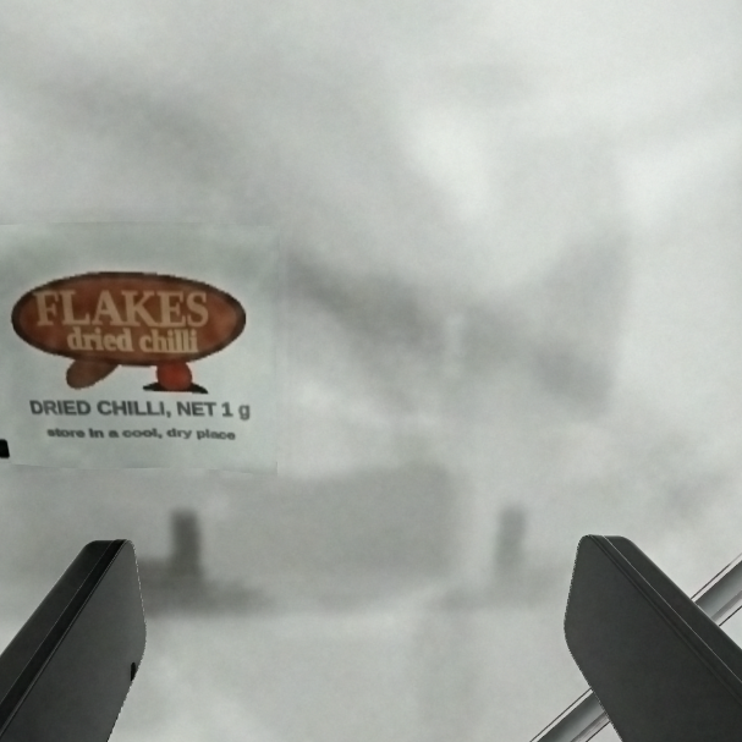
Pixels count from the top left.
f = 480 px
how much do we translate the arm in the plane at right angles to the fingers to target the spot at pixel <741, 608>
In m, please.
right: 0.099 / down: 0.034
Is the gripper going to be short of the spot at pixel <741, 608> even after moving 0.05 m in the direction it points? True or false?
False.
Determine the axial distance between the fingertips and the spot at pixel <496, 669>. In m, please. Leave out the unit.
0.026
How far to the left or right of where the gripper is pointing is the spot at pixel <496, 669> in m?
right: 0.040
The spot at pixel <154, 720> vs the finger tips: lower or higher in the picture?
Lower.
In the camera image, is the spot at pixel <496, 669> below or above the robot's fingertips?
Below.
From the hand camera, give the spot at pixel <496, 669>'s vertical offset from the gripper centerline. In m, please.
down: 0.054
